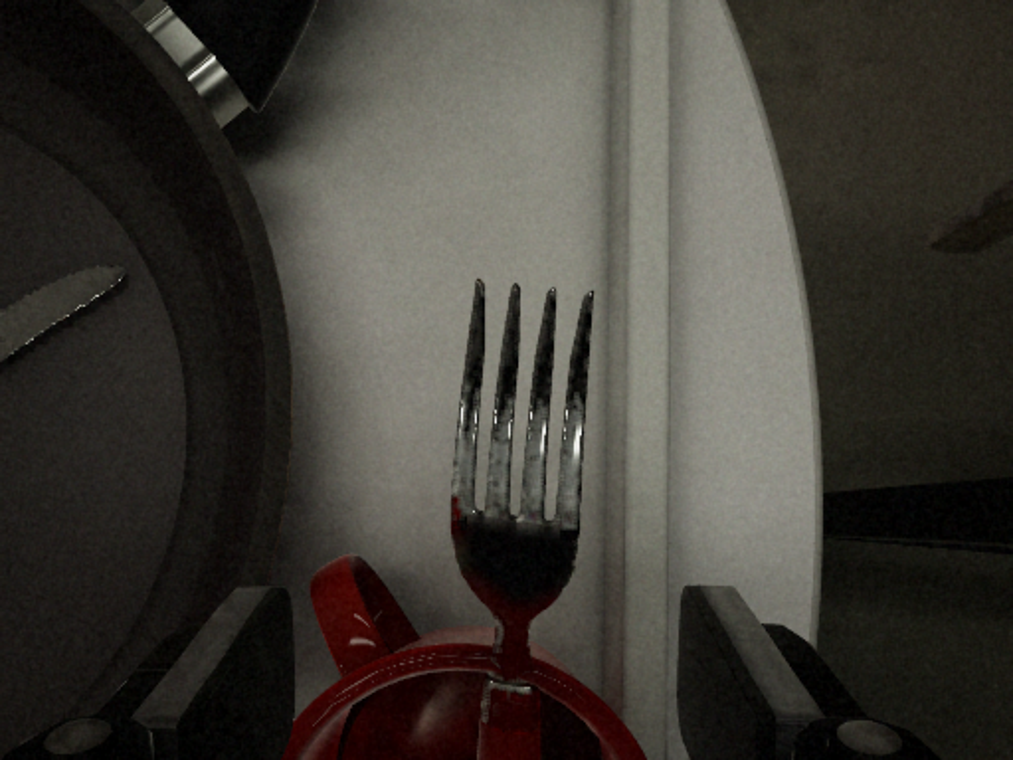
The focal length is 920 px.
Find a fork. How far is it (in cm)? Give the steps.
Position in the image: (533, 549)
Edges: (451, 517), (579, 525)
Apparent span = √((579 − 451)² + (525 − 517)²) = 128 px
True span ≈ 2.4 cm
Distance = focal length × true span ÷ apparent span = 920 × 2.4 ÷ 128 = 17.2 cm
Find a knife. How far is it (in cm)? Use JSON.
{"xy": [88, 285], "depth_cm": 28.3}
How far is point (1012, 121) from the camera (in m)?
1.074
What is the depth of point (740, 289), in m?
0.296
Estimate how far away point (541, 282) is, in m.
0.291
